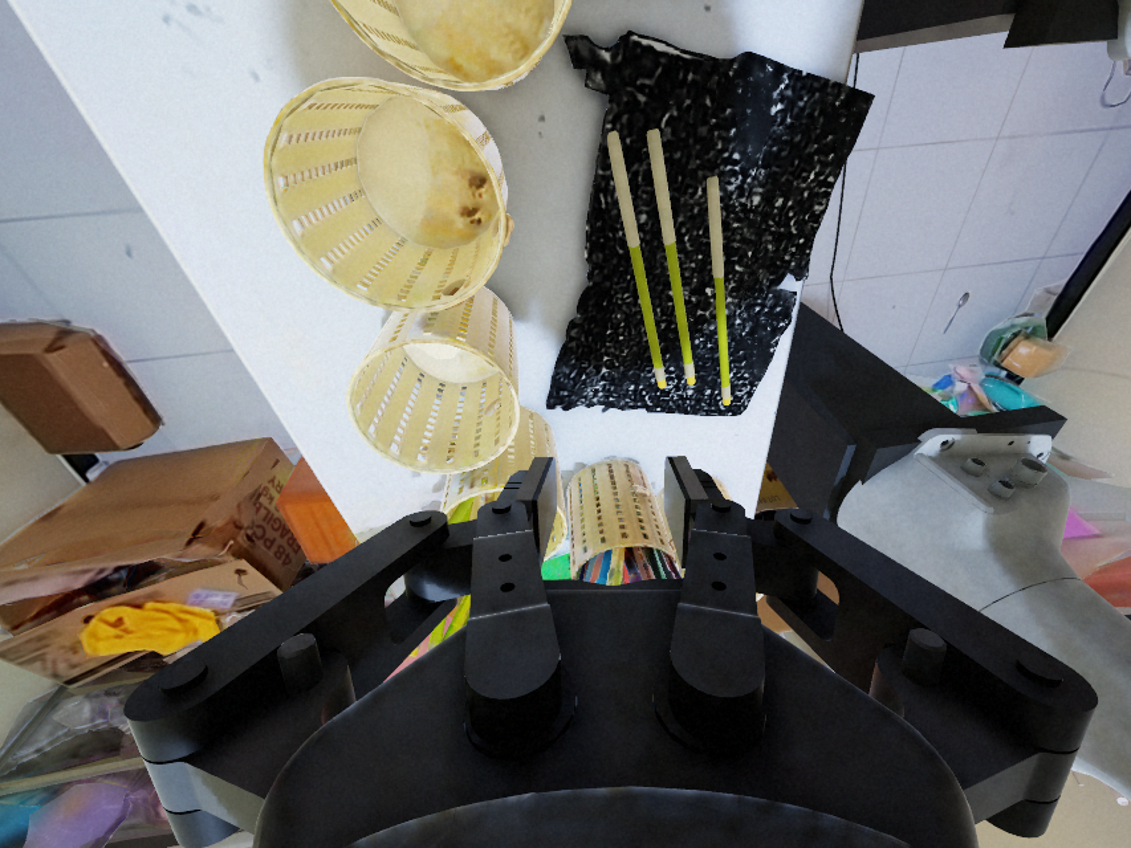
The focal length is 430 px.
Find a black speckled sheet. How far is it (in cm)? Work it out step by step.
Position in the image: (772, 159)
Endpoints: (702, 415), (719, 58)
Apparent span = sqrt((719 - 702)^2 + (415 - 58)^2) = 357 px
Physical span: about 23.6 cm
Depth = focal length * physical span / apparent span = 430 * 23.6 / 357 = 28.4 cm
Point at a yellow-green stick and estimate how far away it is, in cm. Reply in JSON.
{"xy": [614, 137], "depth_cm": 24.2}
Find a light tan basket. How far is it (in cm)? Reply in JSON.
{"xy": [395, 160], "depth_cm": 23.7}
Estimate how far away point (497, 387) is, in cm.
30.3
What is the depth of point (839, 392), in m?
0.514
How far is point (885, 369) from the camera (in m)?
0.550
